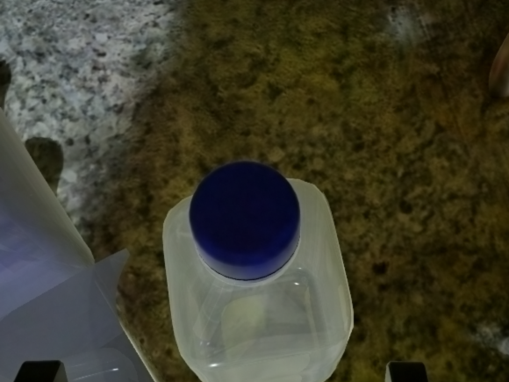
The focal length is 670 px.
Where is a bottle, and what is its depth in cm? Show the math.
Location: (244, 320)
Edge pixels: (170, 306), (346, 275)
Apparent size = √((346 - 170)² + (306 - 275)²) = 179 px
True size ≈ 5.8 cm
Distance = focal length × true size / apparent size = 670 × 5.8 / 179 = 21.7 cm
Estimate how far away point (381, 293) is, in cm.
35.4
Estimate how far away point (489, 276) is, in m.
0.36
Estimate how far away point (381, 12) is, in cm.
42.5
